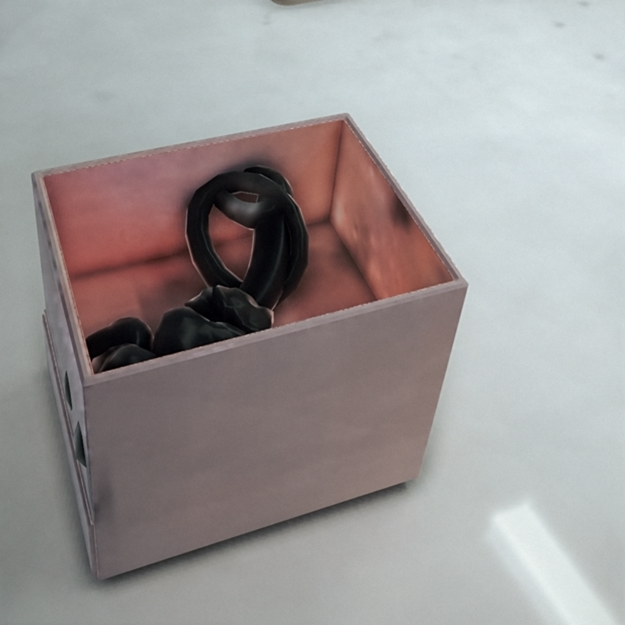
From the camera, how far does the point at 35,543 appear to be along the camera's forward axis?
241 millimetres

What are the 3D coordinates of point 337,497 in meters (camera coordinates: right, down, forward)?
(0.006, 0.043, 0.247)

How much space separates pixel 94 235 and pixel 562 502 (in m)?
0.13

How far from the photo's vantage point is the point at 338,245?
0.27 metres

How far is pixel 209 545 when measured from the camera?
0.798ft

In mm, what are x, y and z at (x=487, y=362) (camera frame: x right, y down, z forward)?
(49, 14, 293)

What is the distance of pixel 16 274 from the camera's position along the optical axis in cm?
30.7

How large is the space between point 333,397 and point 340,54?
0.747 feet

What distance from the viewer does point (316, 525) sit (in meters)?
0.25

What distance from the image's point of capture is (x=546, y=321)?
0.31 meters

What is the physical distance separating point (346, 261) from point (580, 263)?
0.310 ft

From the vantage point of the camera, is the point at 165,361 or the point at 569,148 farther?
the point at 569,148

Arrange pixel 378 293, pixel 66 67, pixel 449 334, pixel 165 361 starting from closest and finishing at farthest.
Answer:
pixel 165 361, pixel 449 334, pixel 378 293, pixel 66 67

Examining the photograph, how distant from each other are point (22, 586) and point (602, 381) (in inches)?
6.30

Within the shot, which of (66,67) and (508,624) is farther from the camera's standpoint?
(66,67)

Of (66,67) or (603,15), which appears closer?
(66,67)

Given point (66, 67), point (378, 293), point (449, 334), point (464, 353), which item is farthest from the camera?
point (66, 67)

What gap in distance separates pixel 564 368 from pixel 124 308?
123mm

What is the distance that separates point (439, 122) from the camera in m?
0.38

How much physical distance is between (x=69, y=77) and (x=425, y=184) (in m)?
0.14

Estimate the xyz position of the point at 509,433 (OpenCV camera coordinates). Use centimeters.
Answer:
(5.1, 3.1, 27.5)

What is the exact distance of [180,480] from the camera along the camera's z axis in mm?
218

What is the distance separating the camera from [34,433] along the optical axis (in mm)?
264
